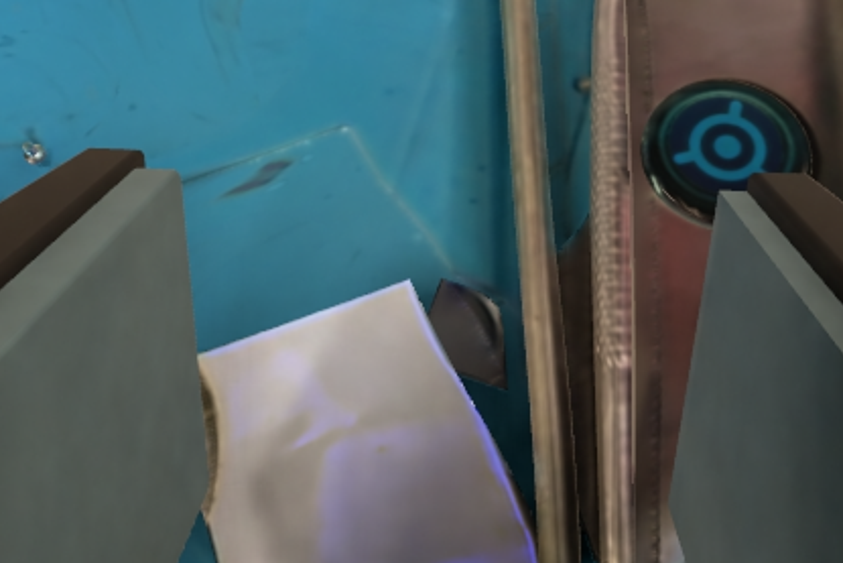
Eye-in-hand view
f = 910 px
Let me know the length of the small dark grey fragment. Use centimeters. About 1.4 cm
If I'm looking through this camera, how far away is the small dark grey fragment, in centimeters? About 9.7 cm
